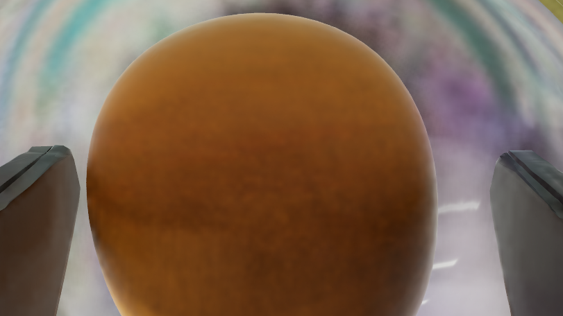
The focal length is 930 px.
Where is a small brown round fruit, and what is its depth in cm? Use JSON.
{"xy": [215, 155], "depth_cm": 12.2}
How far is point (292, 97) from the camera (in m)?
0.125
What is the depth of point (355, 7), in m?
0.155
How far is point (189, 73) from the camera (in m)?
0.129
